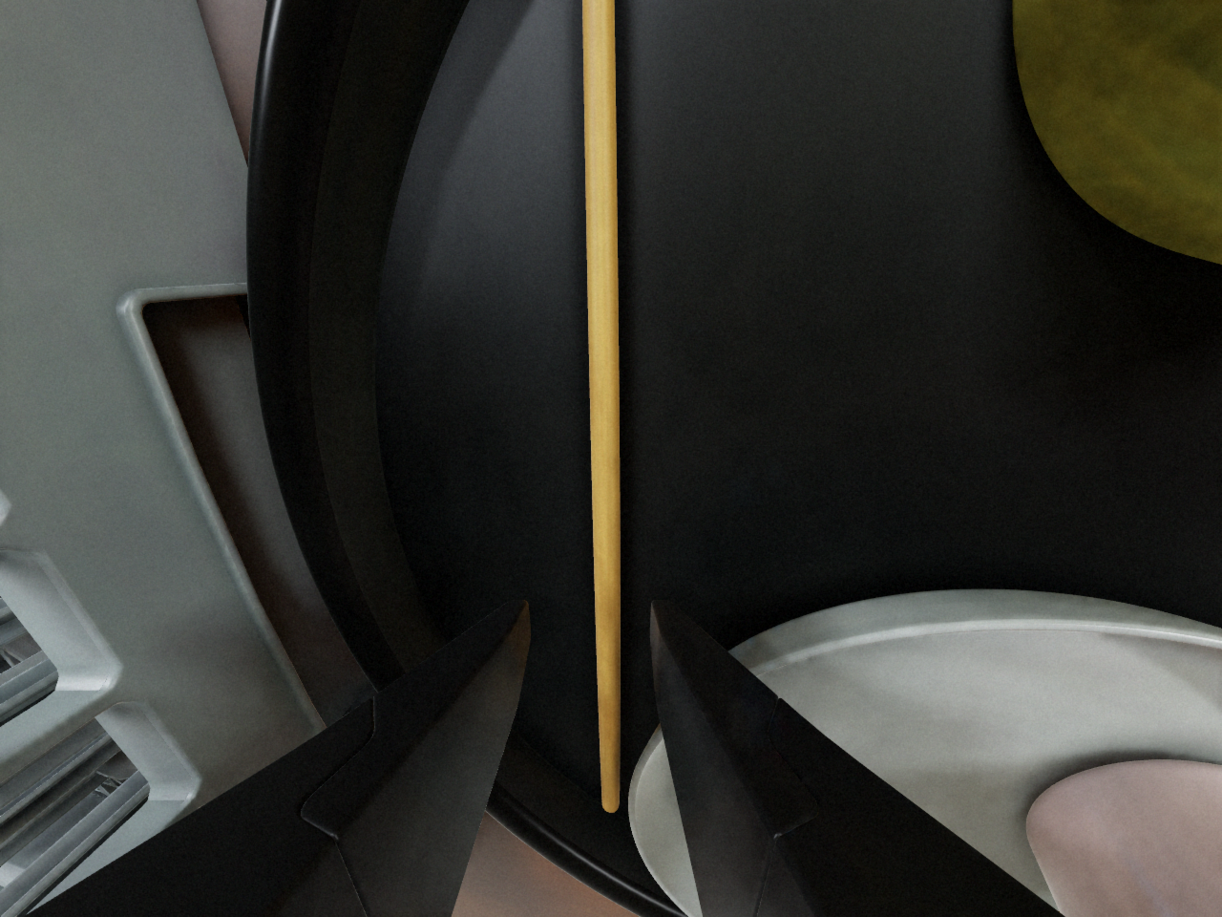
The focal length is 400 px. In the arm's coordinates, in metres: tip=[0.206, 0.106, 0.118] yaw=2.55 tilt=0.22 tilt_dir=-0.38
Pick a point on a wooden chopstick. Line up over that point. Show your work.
Wooden chopstick: pixel (597, 191)
Spot straight below the gripper: (610, 554)
Offset right in the image ≈ -0.003 m
Offset up in the image ≈ 0.083 m
Image right, in the arm's axes = (cos(yaw), sin(yaw)) = (cos(2.55), sin(2.55)) = (-0.830, 0.558)
Image up, in the arm's axes = (-sin(yaw), cos(yaw)) = (-0.558, -0.830)
Move = offset right · image right + offset up · image up = -0.003 · (-0.830, 0.558) + 0.083 · (-0.558, -0.830) = (-0.044, -0.071) m
Goal = tip + move = (0.206, 0.106) + (-0.044, -0.071) = (0.162, 0.035) m
Distance to move = √((-0.044)² + (-0.071)²) = 0.084 m
Lined up before the move (within 0.02 m)? 0.084 ≥ 0.02, so no
